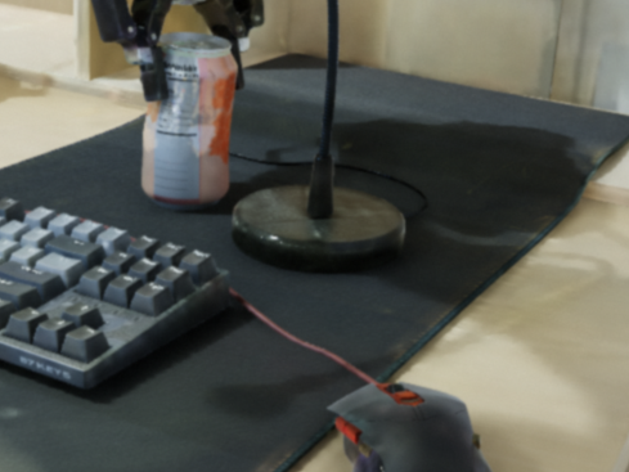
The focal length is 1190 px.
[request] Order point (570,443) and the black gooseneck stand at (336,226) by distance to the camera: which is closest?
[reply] Point (570,443).
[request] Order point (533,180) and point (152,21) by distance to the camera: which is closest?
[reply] Point (152,21).
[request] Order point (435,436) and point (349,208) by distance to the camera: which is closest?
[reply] Point (435,436).
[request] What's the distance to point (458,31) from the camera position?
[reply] 1237 mm.
